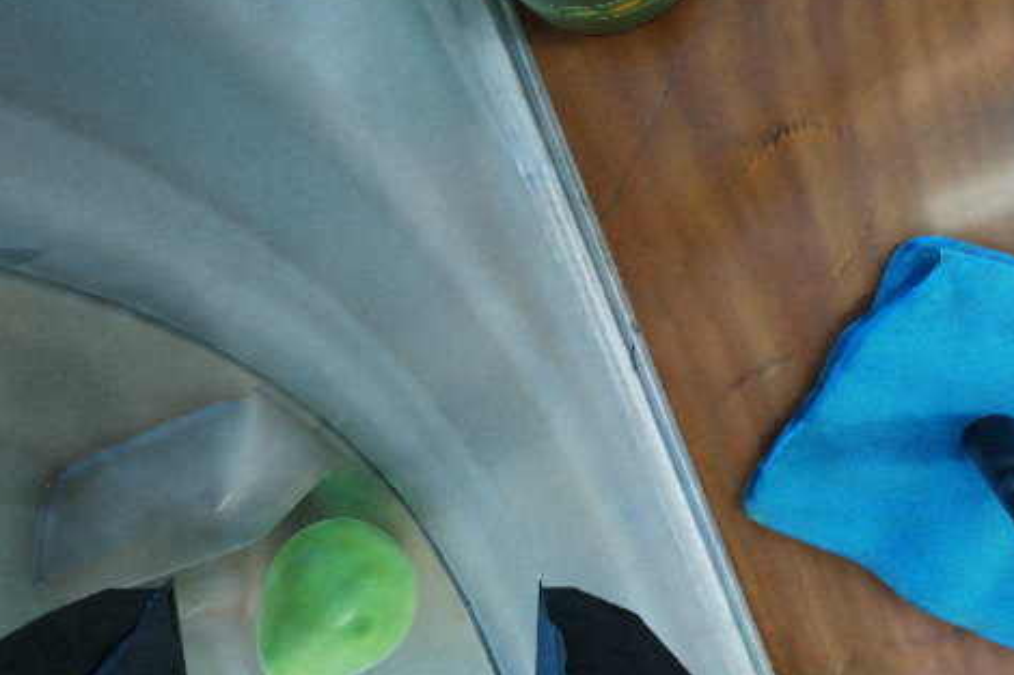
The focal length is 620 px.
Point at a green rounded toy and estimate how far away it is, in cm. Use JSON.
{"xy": [344, 628], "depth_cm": 12.8}
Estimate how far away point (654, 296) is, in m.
0.212
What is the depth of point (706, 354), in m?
0.214
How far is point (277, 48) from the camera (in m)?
0.083
